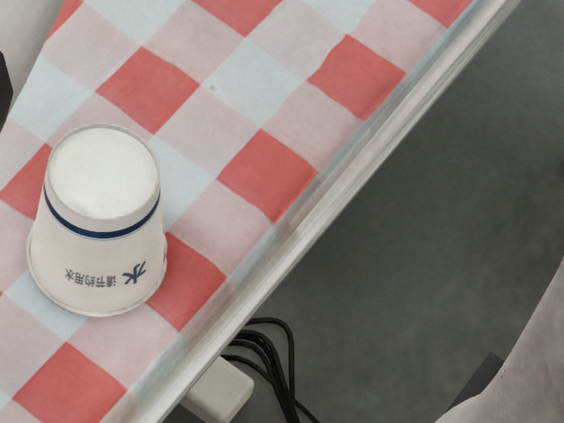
> the white paper cup @ (109, 169) further than 1 metre from cam
Answer yes or no.
No.
> Camera-to-pixel (563, 417) range (m)?
0.651 metres.
> How long would a straight line from the white paper cup @ (109, 169) to pixel (563, 417) be (m)?
0.279 metres.
> Report the depth value at pixel (300, 141). (Unit: m)
0.954 metres.
> What's the depth to pixel (113, 9) (m)?
0.977 metres.
> Give me the depth of pixel (17, 408). (Unit: m)
0.862 metres.
